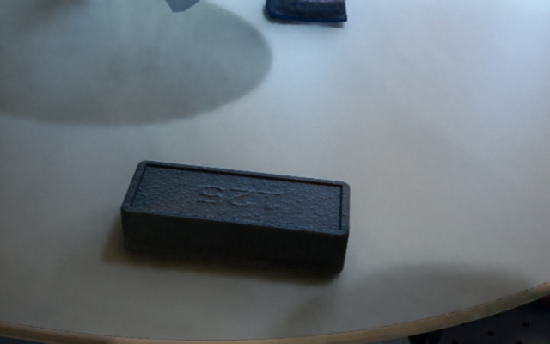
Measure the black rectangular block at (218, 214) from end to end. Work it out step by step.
Real span ~ 12.5 cm
Edge pixels: (122, 203), (349, 229)
Span in the image = sqrt((349 - 122)**2 + (229 - 203)**2) = 228 px
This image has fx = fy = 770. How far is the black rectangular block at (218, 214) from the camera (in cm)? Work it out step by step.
Depth = focal length * real span / span in the image = 770 * 12.5 / 228 = 42.2 cm
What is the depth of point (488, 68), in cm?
63.8
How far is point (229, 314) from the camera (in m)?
0.402
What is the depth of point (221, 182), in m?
0.443
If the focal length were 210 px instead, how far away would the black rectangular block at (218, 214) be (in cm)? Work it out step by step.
Depth = focal length * real span / span in the image = 210 * 12.5 / 228 = 11.5 cm
